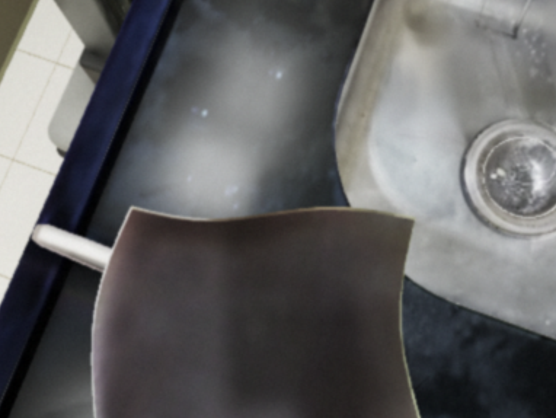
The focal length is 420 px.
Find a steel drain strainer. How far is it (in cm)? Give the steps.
Position in the image: (504, 185)
Edges: (525, 117), (525, 237)
Span in the image = 237 − 117 = 120 px
True span ≈ 11.7 cm
Distance = focal length × true span ÷ span in the image = 420 × 11.7 ÷ 120 = 41.0 cm
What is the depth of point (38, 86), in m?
1.17
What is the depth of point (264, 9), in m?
0.22
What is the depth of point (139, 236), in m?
0.10
